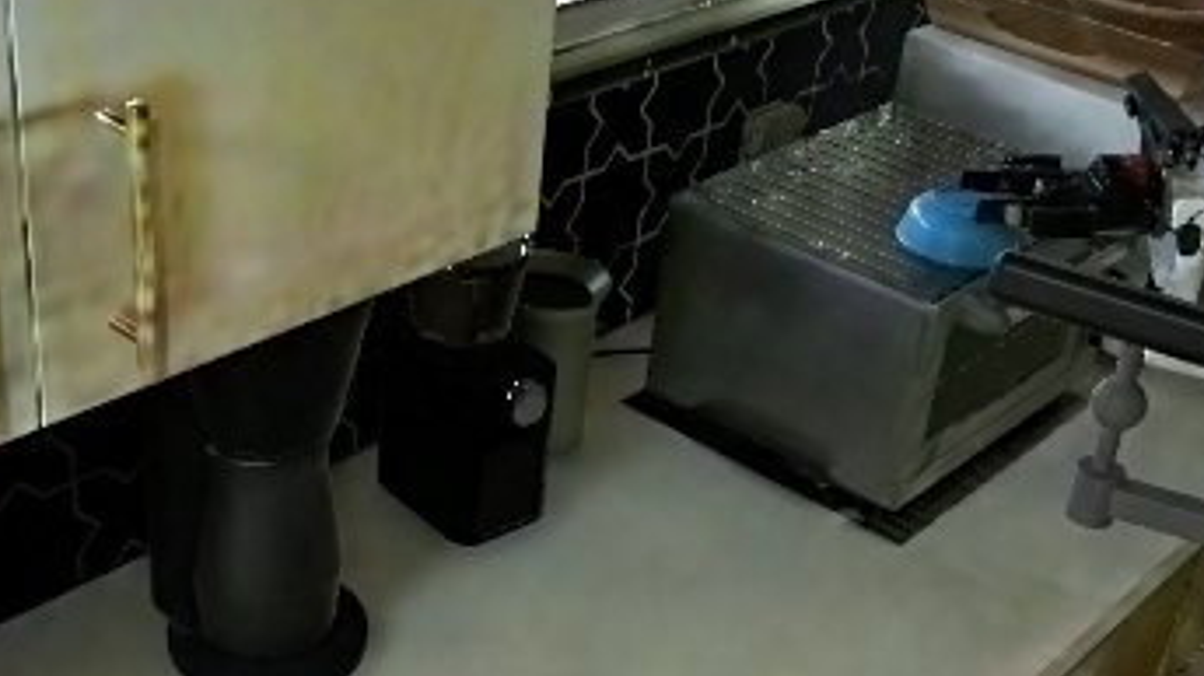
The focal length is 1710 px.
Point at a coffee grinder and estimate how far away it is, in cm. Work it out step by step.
Position in the image: (442, 432)
Opposite edges: (381, 390), (555, 390)
Apparent size = 555 - 381 = 174 px
Real size ~ 16.7 cm
Distance = focal length * real size / apparent size = 1710 * 16.7 / 174 = 164.1 cm
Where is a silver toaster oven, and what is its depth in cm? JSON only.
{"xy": [761, 352], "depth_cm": 167.9}
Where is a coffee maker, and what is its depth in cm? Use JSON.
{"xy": [253, 394], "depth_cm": 124.6}
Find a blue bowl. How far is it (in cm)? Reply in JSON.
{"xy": [950, 236], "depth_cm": 159.4}
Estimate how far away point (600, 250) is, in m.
1.89
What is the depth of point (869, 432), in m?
1.62
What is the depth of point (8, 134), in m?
0.82
